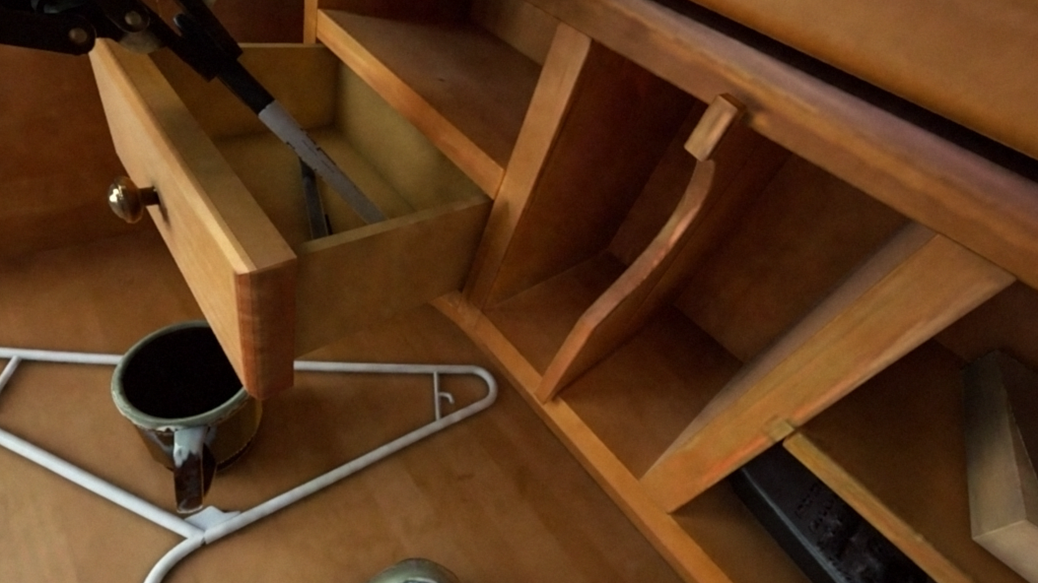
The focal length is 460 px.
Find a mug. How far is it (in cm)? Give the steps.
Position in the image: (173, 416)
Endpoints: (149, 334), (226, 467)
Size in the image = √((226 − 149)² + (467 − 334)²) = 154 px
Real size ≈ 10.4 cm
Depth = focal length × real size / size in the image = 460 × 10.4 / 154 = 31.1 cm
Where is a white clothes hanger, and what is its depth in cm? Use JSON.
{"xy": [198, 533], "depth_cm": 28.5}
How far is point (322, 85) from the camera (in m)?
0.34
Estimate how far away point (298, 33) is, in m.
0.42
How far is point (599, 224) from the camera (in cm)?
31.1
